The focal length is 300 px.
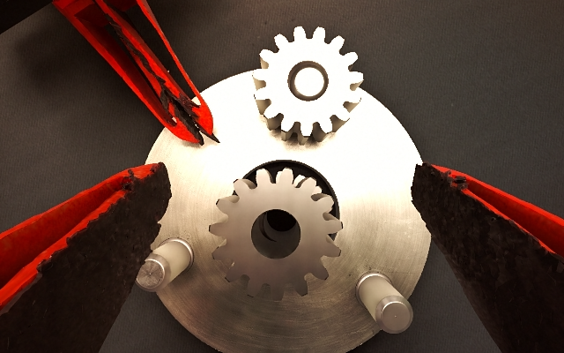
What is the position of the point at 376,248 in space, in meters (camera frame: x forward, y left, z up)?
(0.136, -0.043, -0.033)

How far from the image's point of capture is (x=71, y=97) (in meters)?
0.146

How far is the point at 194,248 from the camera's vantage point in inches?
5.36

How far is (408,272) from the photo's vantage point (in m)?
0.136

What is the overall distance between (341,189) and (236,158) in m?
0.050

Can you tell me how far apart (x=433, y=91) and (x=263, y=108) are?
0.086 metres

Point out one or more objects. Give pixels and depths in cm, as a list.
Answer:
- gear (311,236): 9.3 cm

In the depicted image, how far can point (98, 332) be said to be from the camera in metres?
0.050

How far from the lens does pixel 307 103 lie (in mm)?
111

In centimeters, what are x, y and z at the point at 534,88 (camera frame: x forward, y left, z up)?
(14.5, -12.4, 4.3)

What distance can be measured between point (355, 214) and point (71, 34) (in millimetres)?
163

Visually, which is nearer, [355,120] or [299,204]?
[299,204]

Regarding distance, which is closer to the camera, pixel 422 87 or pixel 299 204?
pixel 299 204

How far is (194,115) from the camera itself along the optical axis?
0.121m

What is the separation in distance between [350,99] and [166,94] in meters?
0.072

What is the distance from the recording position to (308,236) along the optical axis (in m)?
0.093

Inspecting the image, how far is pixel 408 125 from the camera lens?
0.476 ft
